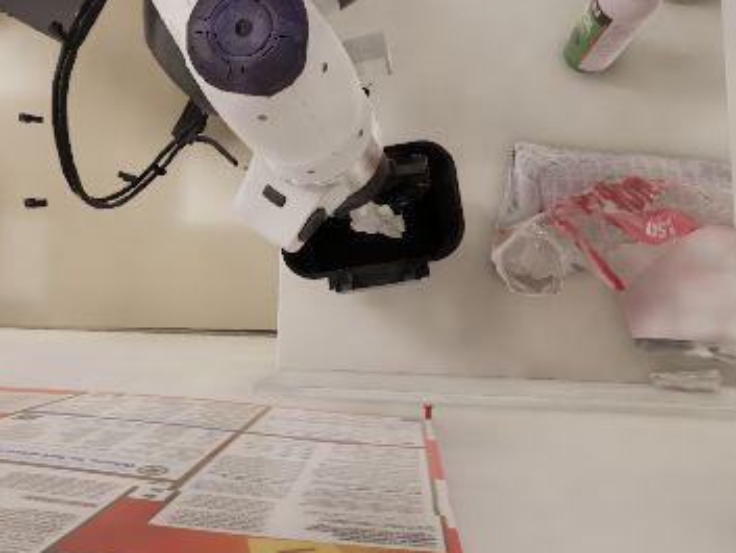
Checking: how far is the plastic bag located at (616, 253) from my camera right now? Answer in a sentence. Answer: Along the camera's viewing axis, the plastic bag located at (616, 253) is 64.5 centimetres out.
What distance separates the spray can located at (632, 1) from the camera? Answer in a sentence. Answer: The camera depth at the spray can located at (632, 1) is 59.5 centimetres.
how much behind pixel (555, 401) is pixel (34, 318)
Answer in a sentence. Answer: Compared with pixel (555, 401), pixel (34, 318) is farther from the lens by 108.8 centimetres.
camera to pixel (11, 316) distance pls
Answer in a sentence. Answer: In this image, the depth of pixel (11, 316) is roughly 169.2 centimetres.
